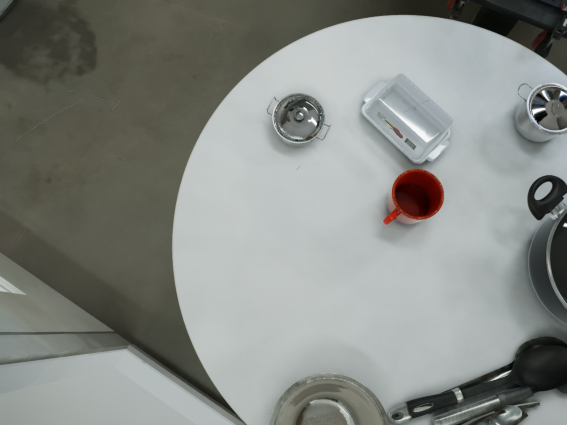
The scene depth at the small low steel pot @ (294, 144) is 109.4 centimeters.
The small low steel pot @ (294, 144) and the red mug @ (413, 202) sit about 25.2 centimeters from each other.
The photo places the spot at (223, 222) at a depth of 107.5 centimeters.
